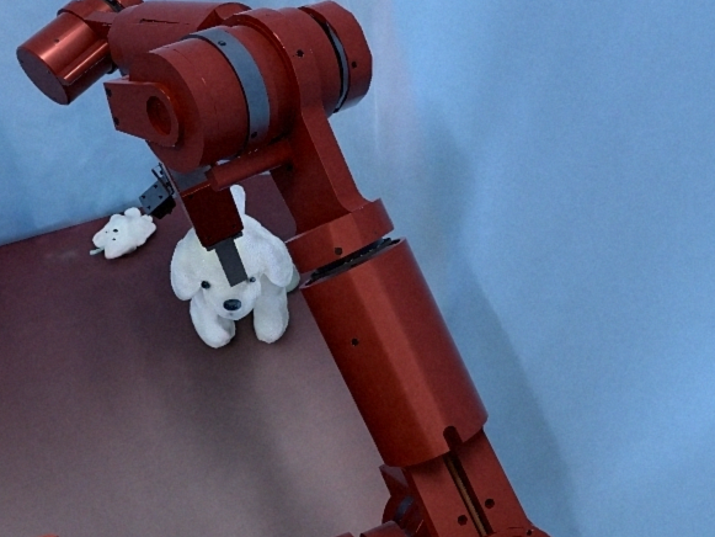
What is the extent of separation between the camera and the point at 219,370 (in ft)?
3.45

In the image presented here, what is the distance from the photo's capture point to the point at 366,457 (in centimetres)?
101.1

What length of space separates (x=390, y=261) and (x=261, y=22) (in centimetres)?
14.0

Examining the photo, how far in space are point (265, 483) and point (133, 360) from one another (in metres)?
0.22

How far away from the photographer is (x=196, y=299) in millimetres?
1021

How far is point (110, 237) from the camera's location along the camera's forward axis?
1.10 meters

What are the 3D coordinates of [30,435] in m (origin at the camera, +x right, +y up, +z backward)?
(-0.375, -0.191, -0.993)

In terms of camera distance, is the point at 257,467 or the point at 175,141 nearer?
the point at 175,141

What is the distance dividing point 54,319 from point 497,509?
73.2 centimetres

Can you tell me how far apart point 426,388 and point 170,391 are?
634 millimetres

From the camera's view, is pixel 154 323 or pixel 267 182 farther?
pixel 267 182

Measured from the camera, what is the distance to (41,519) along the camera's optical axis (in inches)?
37.34

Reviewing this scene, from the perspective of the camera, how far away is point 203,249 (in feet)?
2.99

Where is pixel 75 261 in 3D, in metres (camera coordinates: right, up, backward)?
(-0.359, 0.009, -1.107)

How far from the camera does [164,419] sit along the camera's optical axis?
101.5cm

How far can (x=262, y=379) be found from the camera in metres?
1.05

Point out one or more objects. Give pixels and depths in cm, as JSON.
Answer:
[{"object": "small white plush toy", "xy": [111, 239], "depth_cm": 109.9}]

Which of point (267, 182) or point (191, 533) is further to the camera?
point (267, 182)
